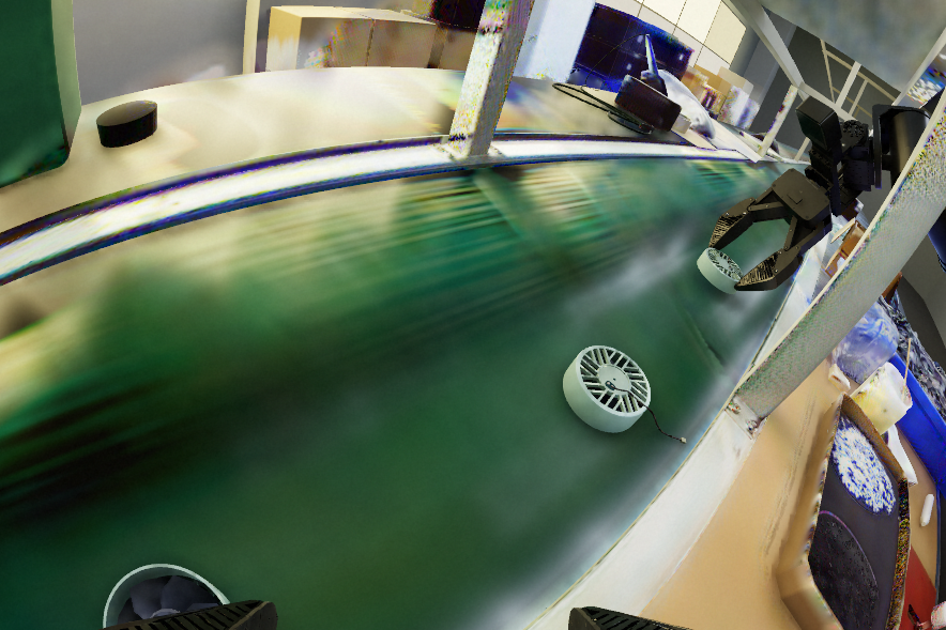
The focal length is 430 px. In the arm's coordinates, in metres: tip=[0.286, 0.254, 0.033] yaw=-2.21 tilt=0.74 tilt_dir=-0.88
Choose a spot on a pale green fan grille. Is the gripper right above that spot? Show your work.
Pale green fan grille: pixel (576, 388)
Spot straight below the gripper: (389, 621)
Gap right in the picture ≈ 0.115 m
Gap up in the picture ≈ 0.147 m
Picture right, in the arm's axes = (cos(yaw), sin(yaw)) = (cos(-2.21), sin(-2.21)) = (-0.597, -0.803)
Picture up, in the arm's axes = (-sin(yaw), cos(yaw)) = (0.803, -0.597)
Move = gap right × picture right + gap up × picture up = 0.115 × (-0.597, -0.803) + 0.147 × (0.803, -0.597) = (0.049, -0.180) m
New position = tip + move = (0.286, 0.254) + (0.049, -0.180) = (0.335, 0.074) m
Length of the move = √(0.049² + (-0.180)²) = 0.187 m
Lined up (within 0.02 m)? 0.187 ≥ 0.02, so no
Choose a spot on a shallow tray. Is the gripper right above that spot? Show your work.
Shallow tray: pixel (797, 597)
Spot straight below the gripper: (389, 621)
Gap right in the picture ≈ 0.268 m
Gap up in the picture ≈ -0.027 m (measured parallel to the ground, though from here the point appears above the landing spot)
Picture right, in the arm's axes = (cos(yaw), sin(yaw)) = (cos(-2.21), sin(-2.21)) = (-0.597, -0.803)
Picture up, in the arm's axes = (-sin(yaw), cos(yaw)) = (0.803, -0.597)
Move = gap right × picture right + gap up × picture up = 0.268 × (-0.597, -0.803) + (-0.027) × (0.803, -0.597) = (-0.182, -0.199) m
New position = tip + move = (0.286, 0.254) + (-0.182, -0.199) = (0.104, 0.055) m
Length of the move = √((-0.182)² + (-0.199)²) = 0.270 m
Lined up (within 0.02 m)? 0.270 ≥ 0.02, so no
